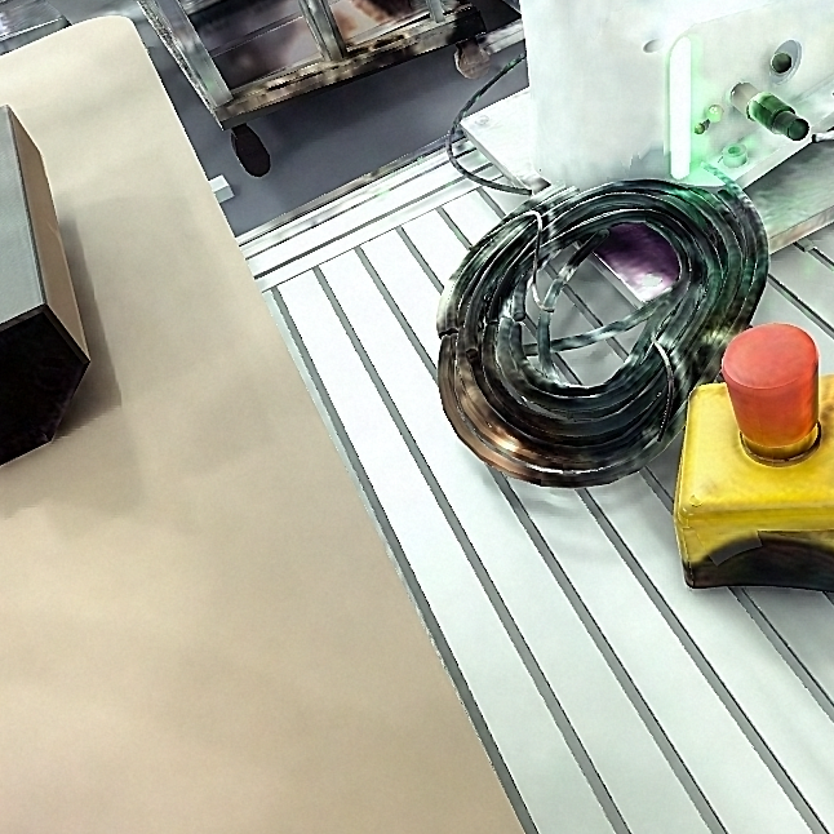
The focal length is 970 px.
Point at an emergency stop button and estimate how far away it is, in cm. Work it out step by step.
Location: (810, 484)
Opposite edges: (780, 587), (795, 326)
Size in pixels = sqrt((795 - 780)^2 + (587 - 326)^2) = 261 px
Actual size ≈ 10.7 cm
Distance = focal length * actual size / size in pixels = 970 * 10.7 / 261 = 39.8 cm
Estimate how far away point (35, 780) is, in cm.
26.4
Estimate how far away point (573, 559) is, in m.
0.434
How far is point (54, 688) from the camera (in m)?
0.283
